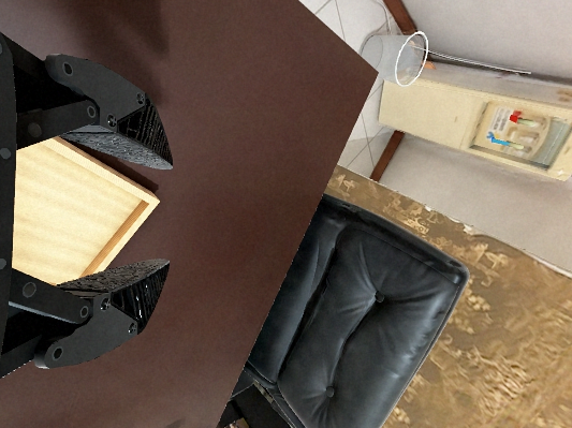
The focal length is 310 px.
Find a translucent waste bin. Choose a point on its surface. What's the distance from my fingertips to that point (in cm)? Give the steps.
Where the fingertips would meet: at (167, 214), depth ≈ 19.7 cm
Translucent waste bin: at (379, 50), depth ≈ 149.4 cm
Forward = object depth − fingertip depth = 149.4 − 19.7 = 129.7 cm
Right of the fingertips ≈ 55.5 cm
Down from the fingertips ≈ -79.5 cm
Total distance = √(forward² + right² + down²) = √(129.7² + 55.5² + (-79.5)²) = 161.9 cm
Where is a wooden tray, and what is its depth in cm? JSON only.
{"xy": [103, 254], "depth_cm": 33.9}
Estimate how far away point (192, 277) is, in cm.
46.8
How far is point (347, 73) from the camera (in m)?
0.476
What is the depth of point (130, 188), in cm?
31.6
